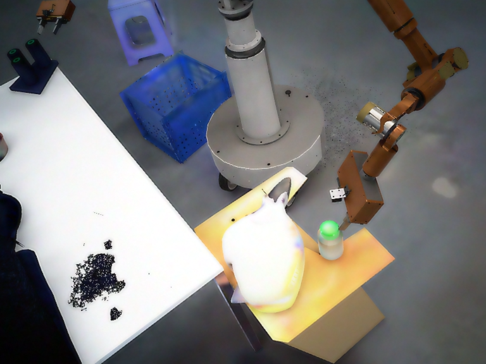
Q: In terms of distance to the camera, which is greater: the dark navy flat slab or the white plastic bag? Answer in a sentence.
A: The dark navy flat slab is farther.
Q: Which is nearer to the camera, would you say: the green-capped bottle or the black thread cone at (28,75)? Tell me briefly.
A: the green-capped bottle
Q: Tell me how far into the scene the tan cardboard box at (329,295) sits, measured from the camera. [m] No need to be exact. Tell me briefly.
A: Estimated at 1.2 m.
Q: Judging from the image, how far is the dark navy flat slab at (21,86) from the white plastic bag at (261,269) (m)? No need to be exact. Tell me briefly.
A: Looks like 1.4 m.
Q: Using depth, how far is the blue plastic crate at (179,126) from the green-capped bottle at (332,250) (m)? No need to be exact. Answer in a sentence.
A: It comes to 1.3 m.
